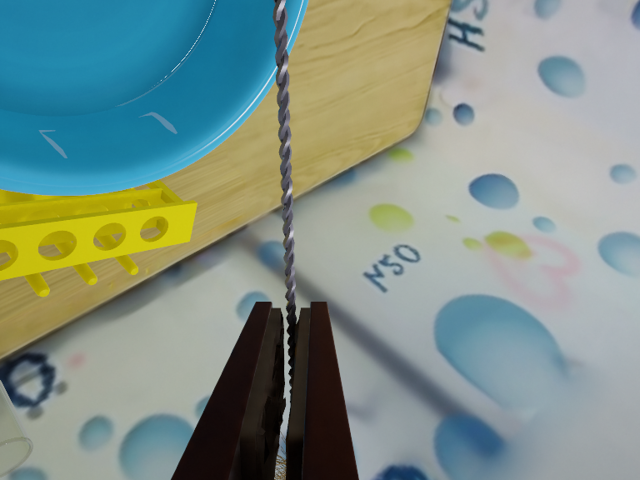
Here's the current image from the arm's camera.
Please determine whether the tube brush at 281,55 is closer to the camera than the surface at 397,92.
(A) No (B) Yes
(B) Yes

Please determine whether the surface at 346,121 is closer to the camera than the surface at 422,98.
(A) No (B) Yes
(B) Yes

Please determine whether the surface at 274,355 is closer to the camera than the surface at 397,114.
(A) No (B) Yes
(B) Yes

